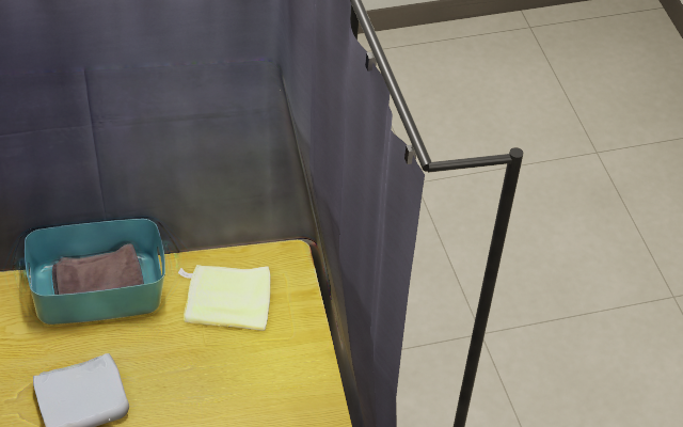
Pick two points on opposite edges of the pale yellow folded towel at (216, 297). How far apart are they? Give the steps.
Physical size ≈ 18.6 cm
Opposite edges: (187, 296), (269, 299)
Size in the image = √((269 - 187)² + (299 - 296)²) = 82 px
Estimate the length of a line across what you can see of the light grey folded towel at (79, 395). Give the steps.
Physical size ≈ 18.2 cm
Opposite edges: (39, 407), (122, 383)
Size in the image = √((122 - 39)² + (407 - 383)²) = 86 px
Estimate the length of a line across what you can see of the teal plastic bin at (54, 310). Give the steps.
Physical size ≈ 30.9 cm
Opposite edges: (27, 279), (165, 263)
Size in the image = √((165 - 27)² + (279 - 263)²) = 139 px
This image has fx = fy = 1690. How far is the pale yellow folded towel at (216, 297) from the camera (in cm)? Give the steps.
Distance = focal length · physical size / size in the image = 1690 · 18.6 / 82 = 383.3 cm
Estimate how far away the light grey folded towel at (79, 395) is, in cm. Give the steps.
Distance = focal length · physical size / size in the image = 1690 · 18.2 / 86 = 357.7 cm
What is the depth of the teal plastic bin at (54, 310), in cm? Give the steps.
Distance = focal length · physical size / size in the image = 1690 · 30.9 / 139 = 375.7 cm
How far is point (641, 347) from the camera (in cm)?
480.5
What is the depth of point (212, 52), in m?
3.57
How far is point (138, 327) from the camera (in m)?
3.80
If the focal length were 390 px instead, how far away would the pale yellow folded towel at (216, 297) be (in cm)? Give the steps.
Distance = focal length · physical size / size in the image = 390 · 18.6 / 82 = 88.5 cm
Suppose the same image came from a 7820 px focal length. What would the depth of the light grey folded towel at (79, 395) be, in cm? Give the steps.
Distance = focal length · physical size / size in the image = 7820 · 18.2 / 86 = 1654.9 cm
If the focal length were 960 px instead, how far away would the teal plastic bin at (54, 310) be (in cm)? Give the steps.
Distance = focal length · physical size / size in the image = 960 · 30.9 / 139 = 213.4 cm
